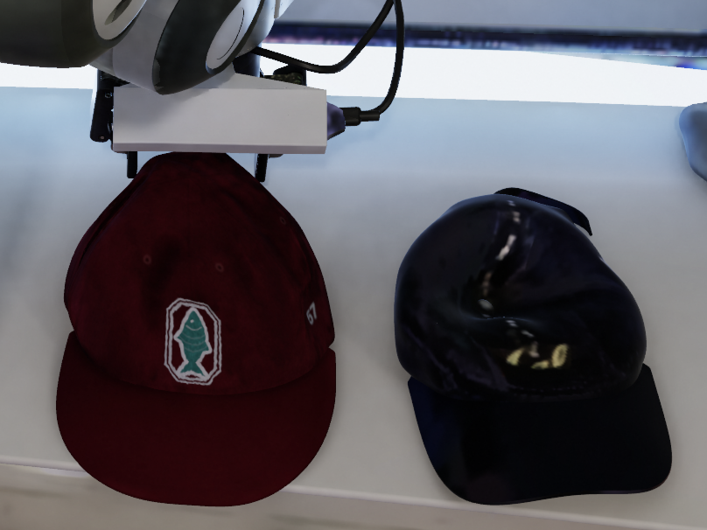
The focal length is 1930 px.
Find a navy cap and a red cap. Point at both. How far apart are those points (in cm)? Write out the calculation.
Navy cap: pixel (516, 328), depth: about 128.5 cm
Red cap: pixel (203, 398), depth: about 125.9 cm
Offset across the image: about 21.3 cm
Depth offset = 128.5 - 125.9 = 2.6 cm
Straight-line distance = sqrt(offset across the image^2 + depth offset^2) = sqrt(21.3^2 + 2.6^2) = 21.5 cm
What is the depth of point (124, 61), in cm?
107.8
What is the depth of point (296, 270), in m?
1.32
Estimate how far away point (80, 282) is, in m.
1.28
